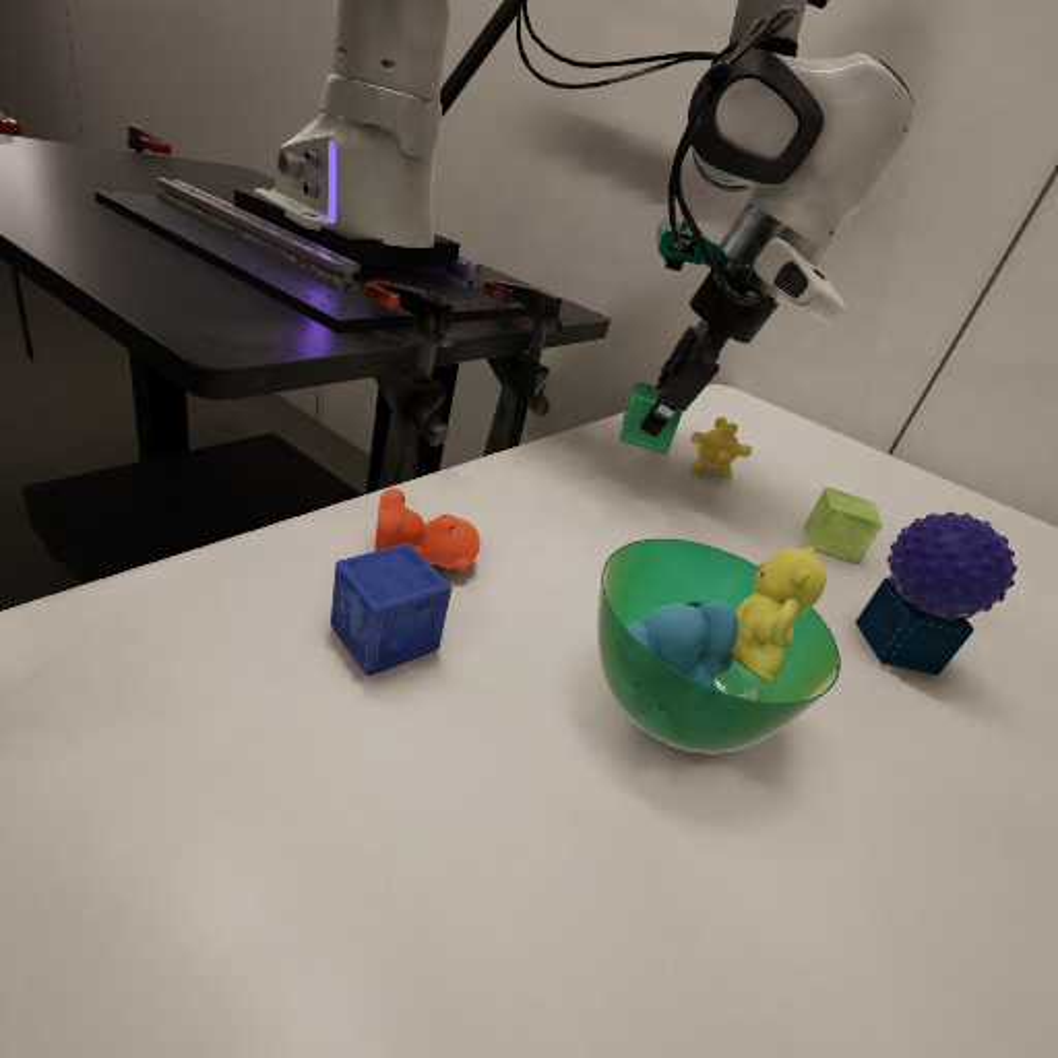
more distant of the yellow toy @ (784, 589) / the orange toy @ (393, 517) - the orange toy
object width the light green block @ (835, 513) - 7.0 centimetres
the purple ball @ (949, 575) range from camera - 47.2 centimetres
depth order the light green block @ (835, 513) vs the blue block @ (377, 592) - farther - the light green block
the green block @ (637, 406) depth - 66.9 centimetres
